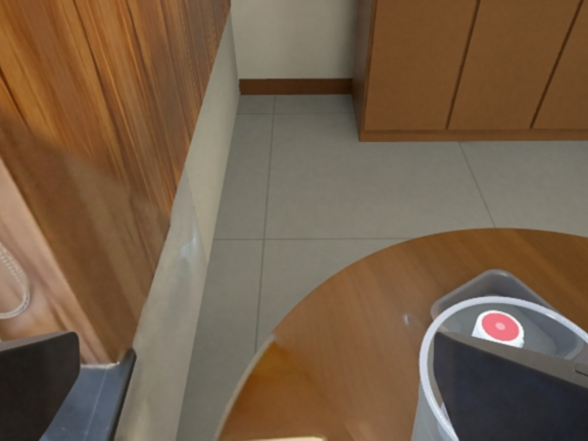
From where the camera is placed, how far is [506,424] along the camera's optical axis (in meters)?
0.073

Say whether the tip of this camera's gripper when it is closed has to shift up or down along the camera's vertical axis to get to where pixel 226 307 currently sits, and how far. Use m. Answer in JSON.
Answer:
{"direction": "down", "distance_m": 0.229}

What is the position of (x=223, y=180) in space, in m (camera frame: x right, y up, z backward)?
(-0.275, 0.156, -1.782)

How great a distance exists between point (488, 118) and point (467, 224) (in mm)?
528

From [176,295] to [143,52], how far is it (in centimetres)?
55.4

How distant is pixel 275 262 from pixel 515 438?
142.8 centimetres

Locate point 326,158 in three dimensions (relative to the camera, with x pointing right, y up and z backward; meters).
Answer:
(0.132, 0.254, -1.886)

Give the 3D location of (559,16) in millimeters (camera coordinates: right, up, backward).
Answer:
(916, 702, -1571)

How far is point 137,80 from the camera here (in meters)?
0.847

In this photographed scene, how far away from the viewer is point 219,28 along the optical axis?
1706 mm

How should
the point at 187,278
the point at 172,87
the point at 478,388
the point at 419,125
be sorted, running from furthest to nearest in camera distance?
the point at 419,125 → the point at 187,278 → the point at 172,87 → the point at 478,388

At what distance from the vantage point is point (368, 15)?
5.485ft

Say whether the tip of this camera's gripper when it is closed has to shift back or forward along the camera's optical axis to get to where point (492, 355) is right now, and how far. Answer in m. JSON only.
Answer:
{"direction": "back", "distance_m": 0.029}

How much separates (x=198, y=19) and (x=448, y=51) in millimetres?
897

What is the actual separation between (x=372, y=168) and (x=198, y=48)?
2.691 ft

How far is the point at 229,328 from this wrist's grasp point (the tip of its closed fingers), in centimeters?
125.8

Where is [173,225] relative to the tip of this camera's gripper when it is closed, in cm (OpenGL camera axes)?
(-27.8, 2.1, -98.5)

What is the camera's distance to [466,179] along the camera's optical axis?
5.834 ft

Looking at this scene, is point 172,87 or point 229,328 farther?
point 229,328

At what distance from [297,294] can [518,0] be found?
1.226 meters

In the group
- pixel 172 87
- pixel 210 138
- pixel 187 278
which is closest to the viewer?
pixel 172 87

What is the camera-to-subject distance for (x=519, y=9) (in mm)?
1556

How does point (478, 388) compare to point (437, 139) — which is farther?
point (437, 139)

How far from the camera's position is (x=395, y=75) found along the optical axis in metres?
1.728

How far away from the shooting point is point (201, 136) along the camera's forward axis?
55.39 inches

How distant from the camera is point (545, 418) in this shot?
0.209 feet

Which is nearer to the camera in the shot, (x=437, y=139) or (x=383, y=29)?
(x=383, y=29)
